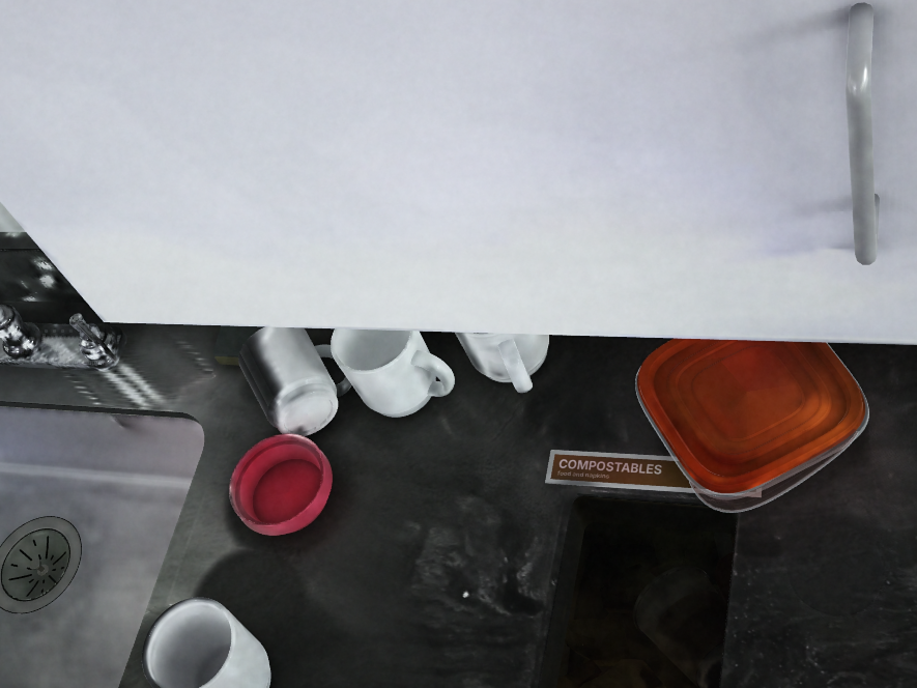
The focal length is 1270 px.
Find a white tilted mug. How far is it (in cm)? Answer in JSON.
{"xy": [273, 376], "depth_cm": 116.9}
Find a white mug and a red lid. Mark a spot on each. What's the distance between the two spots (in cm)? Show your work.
White mug: pixel (370, 364), depth ≈ 120.1 cm
Red lid: pixel (299, 492), depth ≈ 116.2 cm
Gap in the image plane ≈ 13.2 cm
Depth gap = 120.1 − 116.2 = 3.9 cm
Distance = √(gap in the image plane² + depth gap²) = √(13.2² + 3.9²) = 13.8 cm
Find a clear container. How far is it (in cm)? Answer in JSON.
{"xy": [789, 483], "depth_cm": 97.4}
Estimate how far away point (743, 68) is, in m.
0.449
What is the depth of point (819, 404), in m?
1.002
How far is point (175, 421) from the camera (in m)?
1.288
